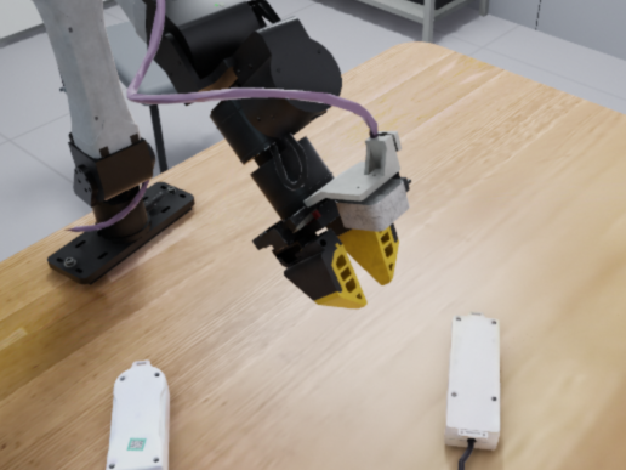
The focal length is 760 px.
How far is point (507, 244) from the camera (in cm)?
99.1
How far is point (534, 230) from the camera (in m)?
1.014
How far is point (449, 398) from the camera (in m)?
0.764
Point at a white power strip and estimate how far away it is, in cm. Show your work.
Pixel: (149, 390)
Opposite edges: (111, 426), (168, 431)
Size in pixels = sqrt((168 - 111)**2 + (431 - 426)**2) = 57 px
True size ~ 5.4 cm
Distance = focal length * true size / size in pixels = 760 * 5.4 / 57 = 72.0 cm
